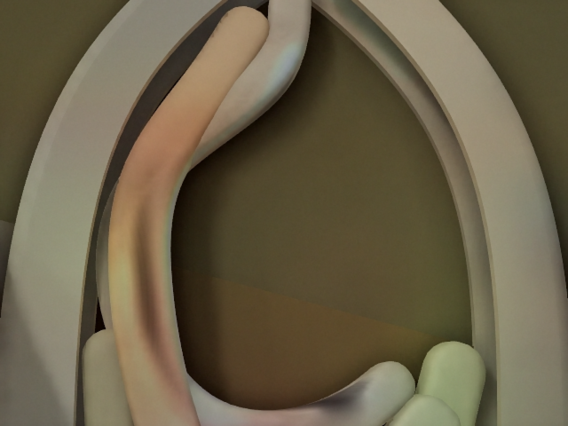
Looking through the camera, the spot at (308,137) is about 0.098 m away.
From the lens, the spot at (32,193) is about 0.084 m away.
Looking through the camera, the spot at (90,316) is about 0.089 m away.
The distance of the spot at (214,149) from the spot at (386,407) is about 0.042 m.
distance from the spot at (23,47) to the spot at (308,137) is roughly 0.046 m
The distance from the spot at (90,316) to the spot at (32,193) is 0.018 m.
The range from the camera to the spot at (386,407) is 0.083 m.
